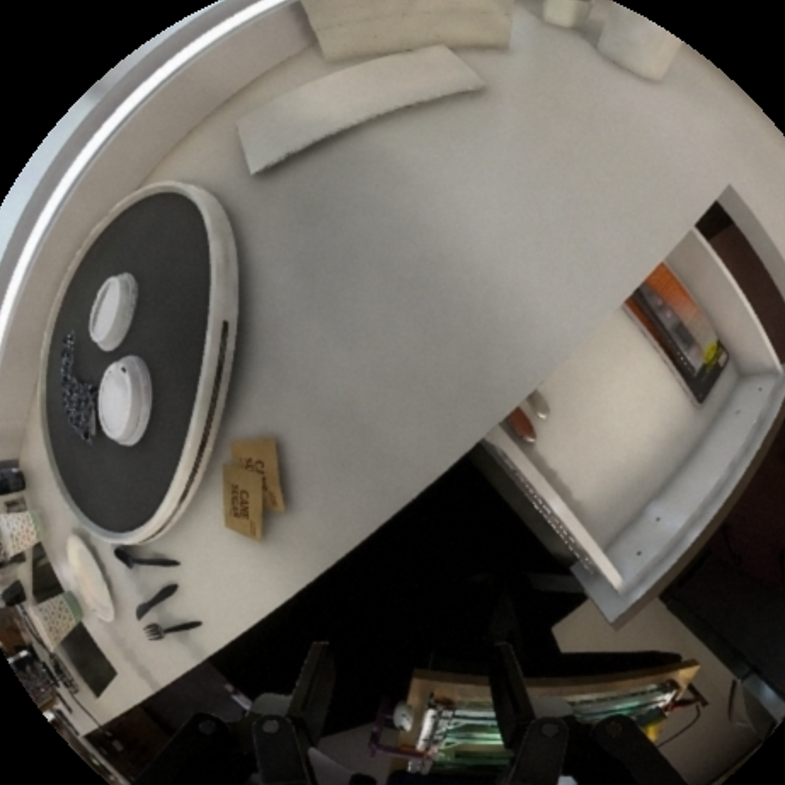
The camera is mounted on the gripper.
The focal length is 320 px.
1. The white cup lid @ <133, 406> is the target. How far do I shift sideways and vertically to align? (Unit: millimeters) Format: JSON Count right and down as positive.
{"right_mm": -258, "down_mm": -94}
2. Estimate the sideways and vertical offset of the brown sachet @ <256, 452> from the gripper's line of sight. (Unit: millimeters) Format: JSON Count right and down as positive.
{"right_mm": -128, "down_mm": -52}
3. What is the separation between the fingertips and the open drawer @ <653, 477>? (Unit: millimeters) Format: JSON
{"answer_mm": 410}
